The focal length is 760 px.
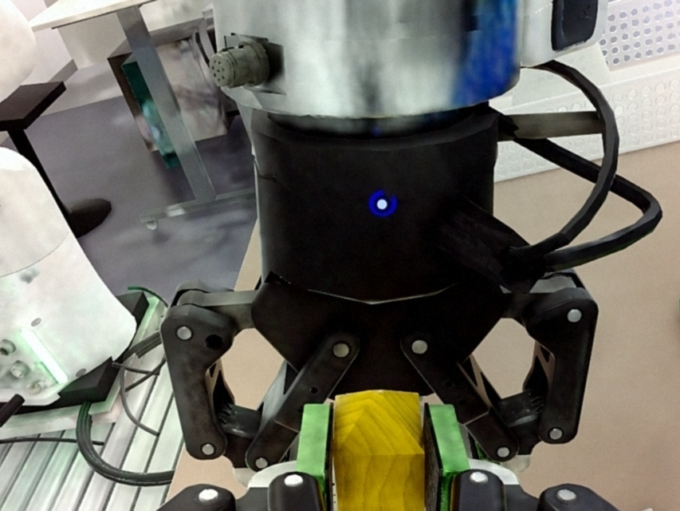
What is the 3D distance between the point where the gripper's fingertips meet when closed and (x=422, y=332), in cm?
4.0

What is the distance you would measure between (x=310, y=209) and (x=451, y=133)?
1.72 inches

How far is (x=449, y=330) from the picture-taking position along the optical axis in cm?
24.8

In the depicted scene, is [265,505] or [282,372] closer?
[265,505]

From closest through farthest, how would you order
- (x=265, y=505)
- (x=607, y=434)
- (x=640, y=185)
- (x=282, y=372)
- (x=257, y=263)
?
1. (x=265, y=505)
2. (x=282, y=372)
3. (x=607, y=434)
4. (x=640, y=185)
5. (x=257, y=263)

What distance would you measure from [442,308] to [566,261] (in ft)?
0.18

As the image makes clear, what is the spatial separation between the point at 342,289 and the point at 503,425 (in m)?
0.09

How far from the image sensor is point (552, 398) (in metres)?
0.26

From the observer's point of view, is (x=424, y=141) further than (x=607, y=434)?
No

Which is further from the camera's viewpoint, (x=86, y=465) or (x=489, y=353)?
(x=86, y=465)

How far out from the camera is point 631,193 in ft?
0.80

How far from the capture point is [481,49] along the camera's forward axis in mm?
187

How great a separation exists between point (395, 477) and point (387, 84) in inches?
4.03

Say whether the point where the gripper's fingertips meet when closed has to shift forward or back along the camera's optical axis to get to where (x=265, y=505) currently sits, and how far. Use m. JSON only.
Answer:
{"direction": "back", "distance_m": 0.045}

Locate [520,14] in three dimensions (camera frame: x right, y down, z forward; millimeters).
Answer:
(48, -64, 201)

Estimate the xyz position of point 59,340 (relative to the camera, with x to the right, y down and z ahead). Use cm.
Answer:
(-29.6, 9.0, 80.5)

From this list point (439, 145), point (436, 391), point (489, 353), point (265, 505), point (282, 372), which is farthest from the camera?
point (489, 353)

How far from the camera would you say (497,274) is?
0.19 meters

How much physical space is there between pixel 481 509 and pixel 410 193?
0.08 m

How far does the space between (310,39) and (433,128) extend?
0.04 metres

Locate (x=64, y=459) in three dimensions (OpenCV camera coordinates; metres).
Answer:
(-0.282, 0.209, 0.780)

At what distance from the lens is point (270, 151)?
21.1cm

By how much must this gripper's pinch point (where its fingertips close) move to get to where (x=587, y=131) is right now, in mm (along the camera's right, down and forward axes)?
(64, -90, 10)

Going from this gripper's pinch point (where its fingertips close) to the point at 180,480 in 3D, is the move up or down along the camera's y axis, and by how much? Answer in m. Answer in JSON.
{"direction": "down", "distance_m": 0.095}

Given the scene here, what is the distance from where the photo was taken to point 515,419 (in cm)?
27.0

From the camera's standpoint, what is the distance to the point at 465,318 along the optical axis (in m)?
0.25

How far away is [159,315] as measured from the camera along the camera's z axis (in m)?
0.95
